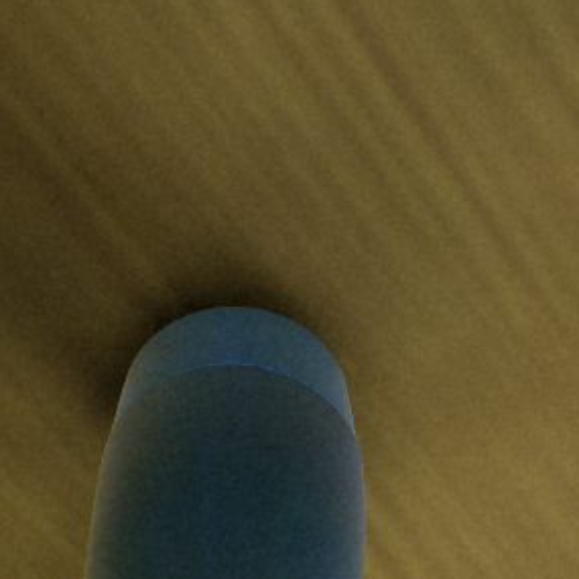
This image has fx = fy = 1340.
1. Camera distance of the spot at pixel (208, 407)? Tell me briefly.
About 15 cm from the camera.
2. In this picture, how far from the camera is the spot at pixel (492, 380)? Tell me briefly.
Around 20 cm.
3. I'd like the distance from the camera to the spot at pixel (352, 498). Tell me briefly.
Maybe 15 cm.
